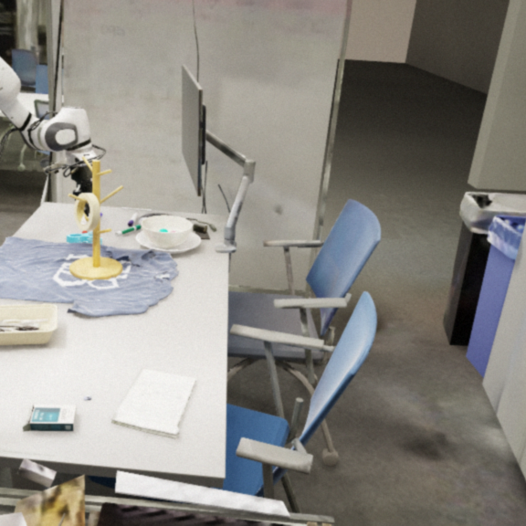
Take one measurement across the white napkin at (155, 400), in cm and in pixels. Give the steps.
Physical size ≈ 13.8 cm
Edges: (126, 392), (185, 409)
Size in the image = √((185 - 126)² + (409 - 392)²) = 61 px
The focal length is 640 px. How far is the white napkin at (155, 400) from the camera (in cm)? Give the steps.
Depth = focal length · physical size / size in the image = 640 · 13.8 / 61 = 144.8 cm
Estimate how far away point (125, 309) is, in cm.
175.8
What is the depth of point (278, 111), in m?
2.96
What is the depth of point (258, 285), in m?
3.30
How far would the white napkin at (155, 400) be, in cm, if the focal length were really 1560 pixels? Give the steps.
Depth = focal length · physical size / size in the image = 1560 · 13.8 / 61 = 352.9 cm
